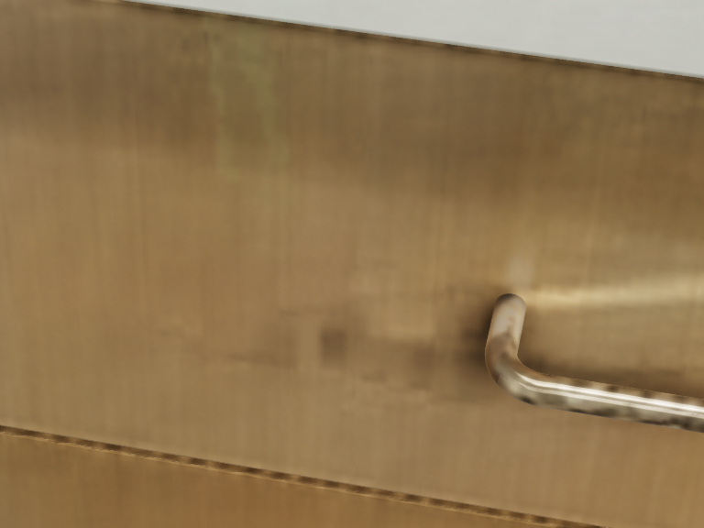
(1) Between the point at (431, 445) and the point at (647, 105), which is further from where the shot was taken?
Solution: the point at (431, 445)
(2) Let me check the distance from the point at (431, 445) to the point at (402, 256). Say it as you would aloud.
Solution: sixty-six millimetres
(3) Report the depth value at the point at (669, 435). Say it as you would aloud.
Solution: four hundred eighty-four millimetres
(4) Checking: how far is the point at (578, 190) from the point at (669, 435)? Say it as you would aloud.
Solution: eighty-two millimetres
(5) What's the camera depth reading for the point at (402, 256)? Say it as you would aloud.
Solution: four hundred sixty-four millimetres
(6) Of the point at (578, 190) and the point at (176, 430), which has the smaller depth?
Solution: the point at (578, 190)
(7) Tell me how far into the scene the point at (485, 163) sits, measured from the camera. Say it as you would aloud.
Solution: four hundred forty-two millimetres
